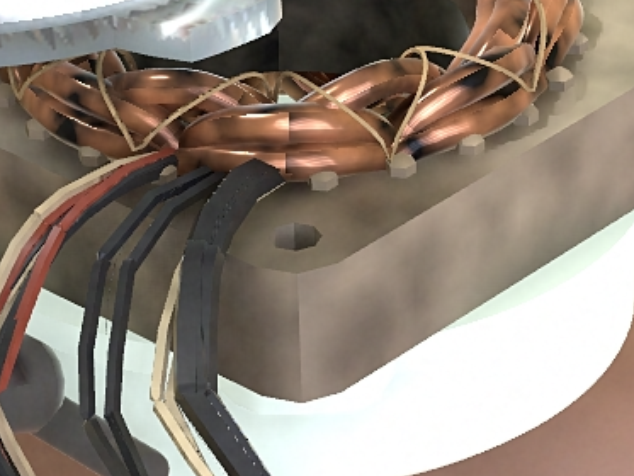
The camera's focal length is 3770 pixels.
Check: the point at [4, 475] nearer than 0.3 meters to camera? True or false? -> False
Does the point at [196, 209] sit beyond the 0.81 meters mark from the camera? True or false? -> False
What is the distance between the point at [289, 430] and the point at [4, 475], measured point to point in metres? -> Looks like 0.045 meters.
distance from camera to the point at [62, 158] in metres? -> 0.513 meters.
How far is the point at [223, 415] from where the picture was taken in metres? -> The depth is 0.475 meters.
